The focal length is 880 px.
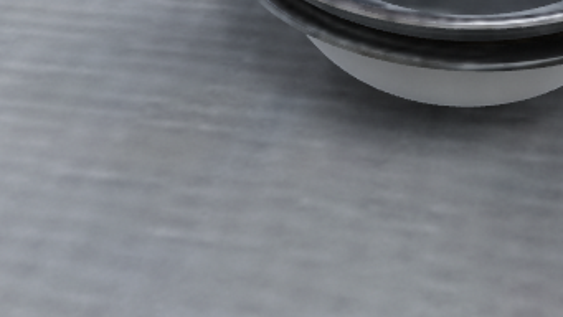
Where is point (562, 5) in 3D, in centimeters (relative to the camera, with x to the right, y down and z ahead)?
(7.1, -4.0, 21.9)

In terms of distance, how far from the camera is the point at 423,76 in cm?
22.5

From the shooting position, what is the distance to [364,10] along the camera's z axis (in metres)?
0.203

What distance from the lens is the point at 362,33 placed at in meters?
0.217

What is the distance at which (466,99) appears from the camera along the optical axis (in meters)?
0.233

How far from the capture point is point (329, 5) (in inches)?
8.36

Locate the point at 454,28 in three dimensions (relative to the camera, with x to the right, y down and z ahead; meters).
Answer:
(0.040, -0.030, 0.200)

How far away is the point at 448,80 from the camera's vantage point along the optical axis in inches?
8.80

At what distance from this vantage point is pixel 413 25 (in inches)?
7.98

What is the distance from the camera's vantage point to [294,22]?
223 mm

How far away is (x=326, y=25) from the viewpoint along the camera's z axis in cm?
22.1
